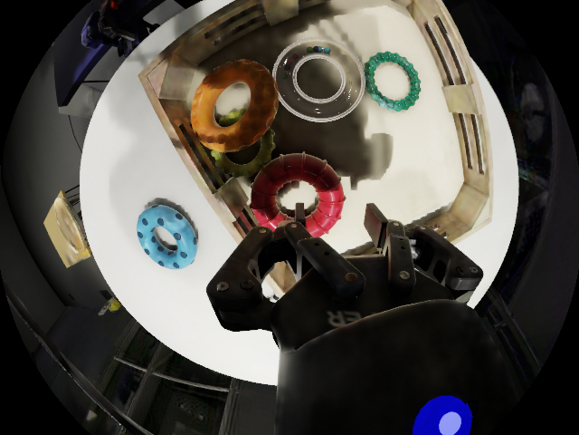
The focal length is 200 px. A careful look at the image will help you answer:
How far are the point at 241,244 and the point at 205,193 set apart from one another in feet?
0.269

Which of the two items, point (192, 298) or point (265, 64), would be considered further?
point (192, 298)

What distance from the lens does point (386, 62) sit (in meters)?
0.145

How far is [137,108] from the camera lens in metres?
0.173

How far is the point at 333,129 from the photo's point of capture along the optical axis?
18.3 centimetres

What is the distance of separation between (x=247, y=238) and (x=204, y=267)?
203 millimetres

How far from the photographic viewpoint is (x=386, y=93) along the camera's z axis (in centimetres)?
16.1

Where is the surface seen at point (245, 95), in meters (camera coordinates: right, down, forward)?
(-0.043, -0.119, 0.170)

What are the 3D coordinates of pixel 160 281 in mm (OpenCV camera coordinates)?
(-231, 114, 300)

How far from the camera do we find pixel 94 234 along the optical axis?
26.6 centimetres

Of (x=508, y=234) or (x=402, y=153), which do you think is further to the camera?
(x=508, y=234)

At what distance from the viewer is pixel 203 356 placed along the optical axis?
440 mm

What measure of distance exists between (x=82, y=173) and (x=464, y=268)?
0.475 meters

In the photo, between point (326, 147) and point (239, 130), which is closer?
point (239, 130)

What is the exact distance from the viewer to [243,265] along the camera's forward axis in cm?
9.1

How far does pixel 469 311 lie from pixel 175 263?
28.7 centimetres

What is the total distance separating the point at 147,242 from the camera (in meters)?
0.229
